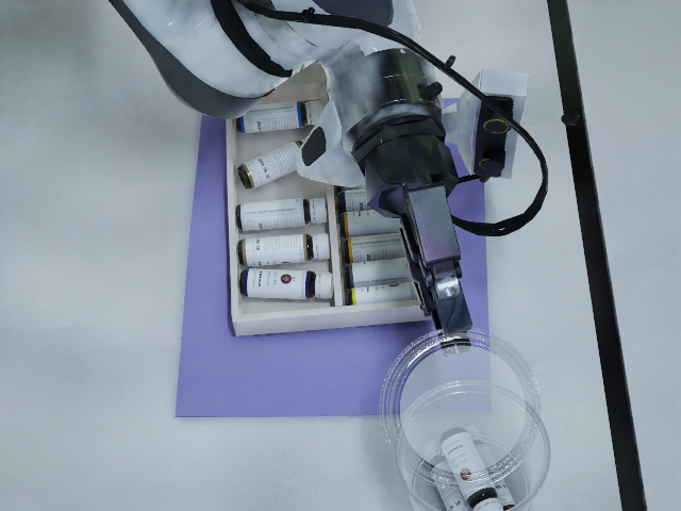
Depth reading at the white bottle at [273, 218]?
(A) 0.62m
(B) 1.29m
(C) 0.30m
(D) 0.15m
B
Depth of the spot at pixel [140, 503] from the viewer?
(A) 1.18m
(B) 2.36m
A
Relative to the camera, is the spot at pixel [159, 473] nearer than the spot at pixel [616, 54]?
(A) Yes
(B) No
A
